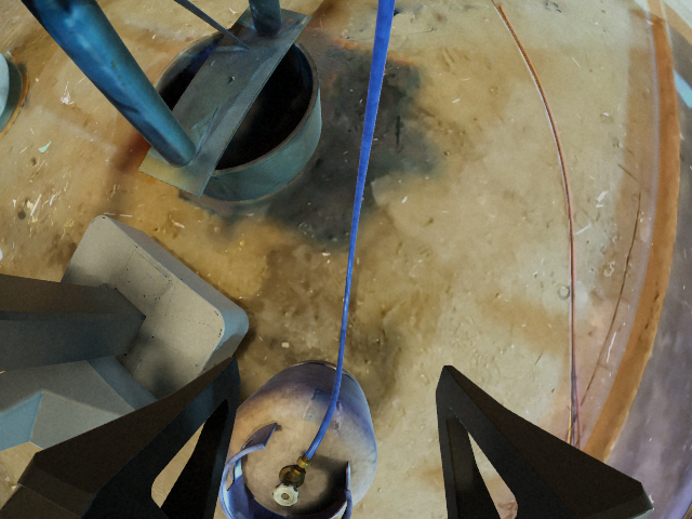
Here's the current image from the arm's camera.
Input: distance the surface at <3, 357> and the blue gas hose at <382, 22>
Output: Approximately 65 centimeters.
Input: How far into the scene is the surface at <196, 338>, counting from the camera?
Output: Approximately 70 centimeters.
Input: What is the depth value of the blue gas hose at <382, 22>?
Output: Approximately 21 centimeters.
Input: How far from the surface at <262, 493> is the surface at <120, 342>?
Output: Approximately 45 centimeters.
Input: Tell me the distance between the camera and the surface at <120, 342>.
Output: Approximately 65 centimeters.
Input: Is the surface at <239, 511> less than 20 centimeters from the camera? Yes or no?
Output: No.
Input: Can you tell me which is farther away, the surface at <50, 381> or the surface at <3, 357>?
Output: The surface at <50, 381>.
